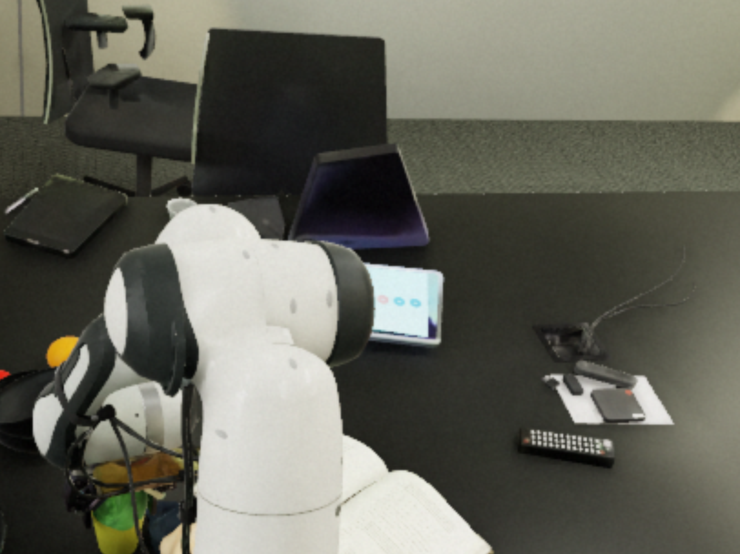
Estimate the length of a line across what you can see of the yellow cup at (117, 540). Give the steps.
Physical size ≈ 6.2 cm
Edges: (96, 533), (136, 547)
Apparent size = √((136 − 96)² + (547 − 533)²) = 42 px
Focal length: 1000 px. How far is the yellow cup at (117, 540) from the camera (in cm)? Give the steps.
Distance from the camera = focal length × physical size / apparent size = 1000 × 6.2 / 42 = 147.6 cm
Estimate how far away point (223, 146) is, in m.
2.482
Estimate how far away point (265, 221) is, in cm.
219.0
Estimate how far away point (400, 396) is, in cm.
178.4
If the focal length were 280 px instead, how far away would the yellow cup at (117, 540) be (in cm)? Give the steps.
Distance from the camera = focal length × physical size / apparent size = 280 × 6.2 / 42 = 41.3 cm
